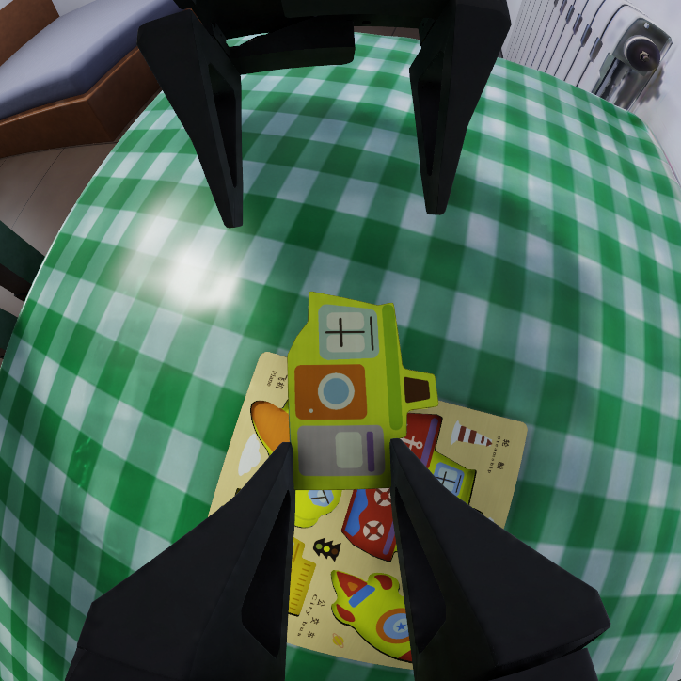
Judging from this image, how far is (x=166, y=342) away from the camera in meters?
0.229

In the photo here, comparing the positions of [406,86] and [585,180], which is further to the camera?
[406,86]

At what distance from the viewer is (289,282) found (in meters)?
0.238

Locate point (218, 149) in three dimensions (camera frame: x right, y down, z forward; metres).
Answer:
(-0.039, -0.061, 0.097)

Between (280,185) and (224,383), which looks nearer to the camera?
(224,383)

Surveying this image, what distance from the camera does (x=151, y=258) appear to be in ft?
0.826

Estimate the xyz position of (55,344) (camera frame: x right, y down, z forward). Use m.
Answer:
(-0.245, 0.004, 0.232)

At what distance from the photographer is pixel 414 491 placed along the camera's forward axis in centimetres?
7.0

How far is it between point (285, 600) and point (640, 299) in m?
0.334

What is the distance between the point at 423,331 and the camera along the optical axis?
22.4cm

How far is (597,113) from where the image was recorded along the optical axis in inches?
12.29

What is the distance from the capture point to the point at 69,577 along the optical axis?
0.568 feet

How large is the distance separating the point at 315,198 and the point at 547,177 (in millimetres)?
221

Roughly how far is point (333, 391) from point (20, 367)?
0.317 meters

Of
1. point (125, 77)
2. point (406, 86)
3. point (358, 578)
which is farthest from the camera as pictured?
point (125, 77)

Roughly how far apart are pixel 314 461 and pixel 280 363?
0.118 m

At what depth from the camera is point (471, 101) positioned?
3.43 inches

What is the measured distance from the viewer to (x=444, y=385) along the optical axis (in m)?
0.213

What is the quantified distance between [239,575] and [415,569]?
0.052 meters

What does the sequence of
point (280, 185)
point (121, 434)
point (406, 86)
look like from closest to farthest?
point (121, 434) → point (280, 185) → point (406, 86)

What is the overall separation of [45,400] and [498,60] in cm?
64.9

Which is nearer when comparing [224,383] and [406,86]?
[224,383]

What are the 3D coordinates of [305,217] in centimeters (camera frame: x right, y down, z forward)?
(-2.7, -9.3, 25.5)
